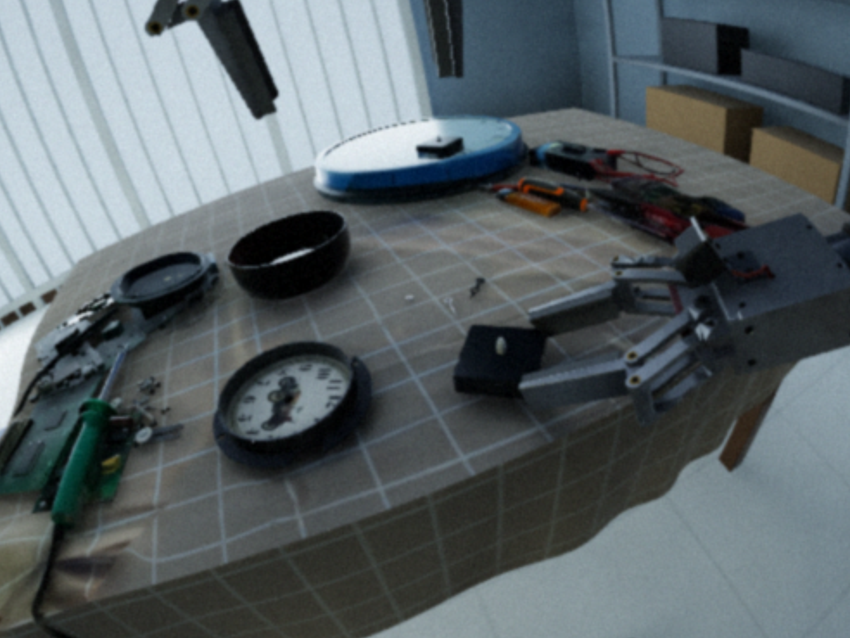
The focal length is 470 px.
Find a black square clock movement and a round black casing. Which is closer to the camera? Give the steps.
Black square clock movement: at (498, 374), depth ~ 28.8 cm
Round black casing: at (279, 275), depth ~ 43.5 cm
Comparison: 28.8 < 43.5
Closer to the camera: black square clock movement
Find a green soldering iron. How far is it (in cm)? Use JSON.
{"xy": [68, 490], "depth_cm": 29.5}
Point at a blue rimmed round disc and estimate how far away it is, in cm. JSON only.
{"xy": [370, 161], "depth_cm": 64.5}
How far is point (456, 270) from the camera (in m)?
0.440
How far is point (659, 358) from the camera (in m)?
0.206
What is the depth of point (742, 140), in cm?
129.1
